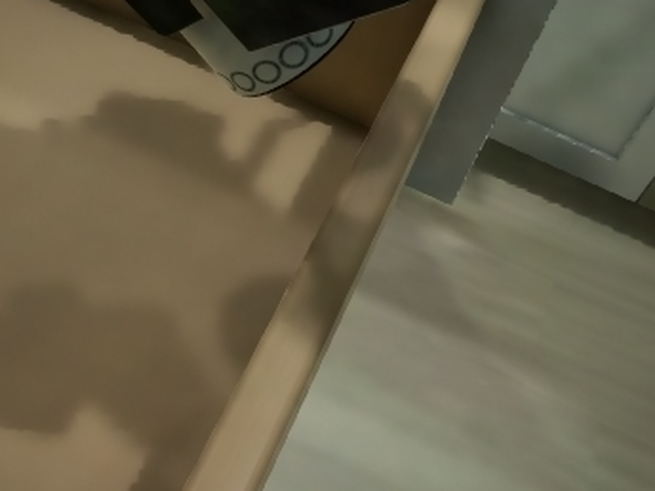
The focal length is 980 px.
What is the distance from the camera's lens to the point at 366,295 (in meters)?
1.299

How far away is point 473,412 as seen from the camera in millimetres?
1233

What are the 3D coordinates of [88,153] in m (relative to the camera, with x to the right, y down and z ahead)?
(-0.093, -0.036, 0.383)

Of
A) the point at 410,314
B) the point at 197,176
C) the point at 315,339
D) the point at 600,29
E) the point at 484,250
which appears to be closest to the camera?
the point at 315,339

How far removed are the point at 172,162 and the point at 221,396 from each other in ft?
0.337

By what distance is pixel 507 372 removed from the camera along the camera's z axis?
1.277 metres

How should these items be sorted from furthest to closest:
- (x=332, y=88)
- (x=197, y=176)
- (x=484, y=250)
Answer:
1. (x=484, y=250)
2. (x=332, y=88)
3. (x=197, y=176)

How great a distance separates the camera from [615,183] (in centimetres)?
137.0

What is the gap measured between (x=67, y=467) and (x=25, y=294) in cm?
6.5

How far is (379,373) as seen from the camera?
48.66 inches

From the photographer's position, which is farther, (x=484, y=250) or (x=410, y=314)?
(x=484, y=250)

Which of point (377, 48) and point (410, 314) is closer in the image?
point (377, 48)

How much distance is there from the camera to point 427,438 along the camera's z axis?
119.9 cm

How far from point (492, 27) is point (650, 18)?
2.863 feet

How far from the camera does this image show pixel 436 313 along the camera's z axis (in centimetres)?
130.7

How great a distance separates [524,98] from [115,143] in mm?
1018

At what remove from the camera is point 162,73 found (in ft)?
1.362

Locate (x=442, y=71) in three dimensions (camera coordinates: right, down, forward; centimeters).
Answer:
(3.9, -5.9, 33.0)

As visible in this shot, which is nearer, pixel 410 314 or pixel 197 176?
pixel 197 176

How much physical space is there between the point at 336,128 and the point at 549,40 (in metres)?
0.900

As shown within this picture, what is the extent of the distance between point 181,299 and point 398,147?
0.103 metres

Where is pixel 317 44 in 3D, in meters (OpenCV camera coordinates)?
(-0.003, -0.056, 0.273)

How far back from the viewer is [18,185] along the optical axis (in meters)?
0.368
